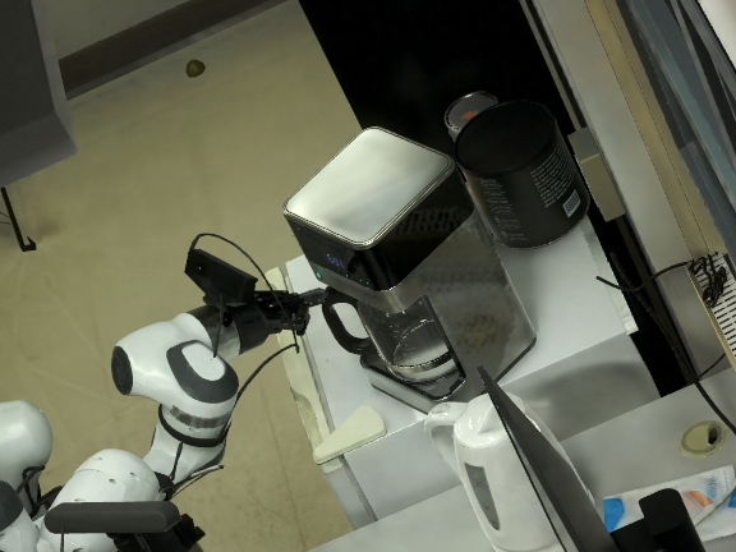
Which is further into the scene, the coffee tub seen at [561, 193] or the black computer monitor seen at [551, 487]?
The coffee tub lies farther out.
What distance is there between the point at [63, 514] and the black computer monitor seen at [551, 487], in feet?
It's about 1.9 ft.
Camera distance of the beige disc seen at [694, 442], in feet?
Looks like 14.4 ft.
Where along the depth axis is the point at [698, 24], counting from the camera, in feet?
8.9 ft from the camera.
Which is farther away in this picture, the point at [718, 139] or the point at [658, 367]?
My answer is the point at [658, 367].
